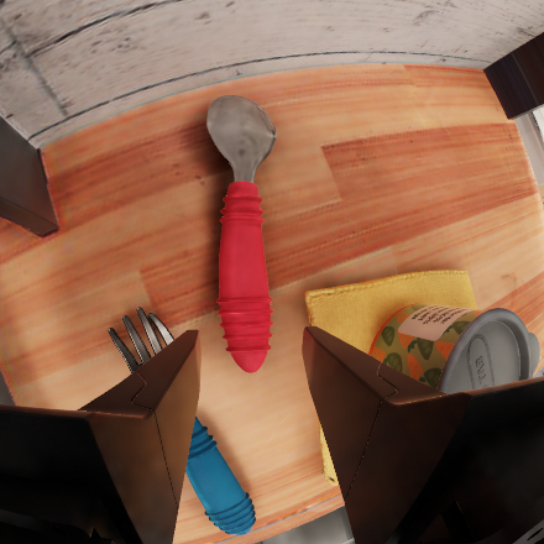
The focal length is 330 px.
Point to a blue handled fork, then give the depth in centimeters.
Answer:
(210, 492), 12.8 centimeters

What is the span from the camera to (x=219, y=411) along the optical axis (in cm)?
14.8

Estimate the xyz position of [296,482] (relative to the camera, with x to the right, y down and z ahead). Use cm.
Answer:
(1.7, 11.5, 15.7)

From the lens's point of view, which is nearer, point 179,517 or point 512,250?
point 179,517

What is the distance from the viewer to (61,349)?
0.131 metres

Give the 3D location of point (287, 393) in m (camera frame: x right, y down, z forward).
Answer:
(0.009, 0.060, 0.157)

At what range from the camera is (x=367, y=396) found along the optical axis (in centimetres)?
6.5

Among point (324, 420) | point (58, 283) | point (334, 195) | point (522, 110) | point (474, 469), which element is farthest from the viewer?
point (522, 110)

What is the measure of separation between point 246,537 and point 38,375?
15.0cm

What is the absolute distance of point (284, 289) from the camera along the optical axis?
15.8 cm

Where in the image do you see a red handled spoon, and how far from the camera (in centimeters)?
(251, 301), 14.0 centimeters

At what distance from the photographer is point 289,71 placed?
165 mm

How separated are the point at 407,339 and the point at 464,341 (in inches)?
1.25

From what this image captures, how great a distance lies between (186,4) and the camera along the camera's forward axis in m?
0.089

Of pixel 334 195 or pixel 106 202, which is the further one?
pixel 334 195

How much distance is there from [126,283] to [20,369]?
0.073 meters

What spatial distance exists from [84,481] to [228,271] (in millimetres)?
112

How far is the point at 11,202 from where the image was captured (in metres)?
0.085

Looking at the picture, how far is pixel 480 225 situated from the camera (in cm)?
19.3
